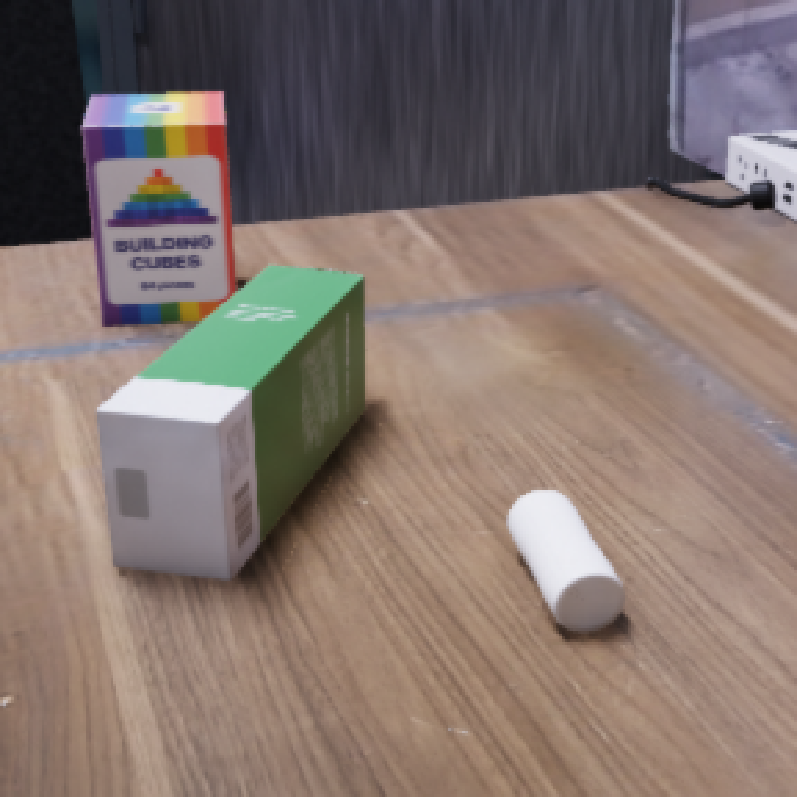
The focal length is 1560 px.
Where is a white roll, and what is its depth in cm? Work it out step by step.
Location: (535, 524)
Edges: (536, 578), (594, 543)
Span in the image = sqrt((594 - 536)^2 + (578 - 543)^2) = 68 px
True span: about 2.9 cm
Depth = focal length * true span / span in the image = 1560 * 2.9 / 68 = 66.5 cm
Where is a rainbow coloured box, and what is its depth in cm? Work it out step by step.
Location: (181, 181)
Edges: (152, 94), (167, 323)
Span in the image = sqrt((167 - 152)^2 + (323 - 94)^2) = 229 px
True span: about 14.5 cm
Depth = focal length * true span / span in the image = 1560 * 14.5 / 229 = 98.8 cm
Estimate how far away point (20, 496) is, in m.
0.756
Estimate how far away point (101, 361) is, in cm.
91.5
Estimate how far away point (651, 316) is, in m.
0.999
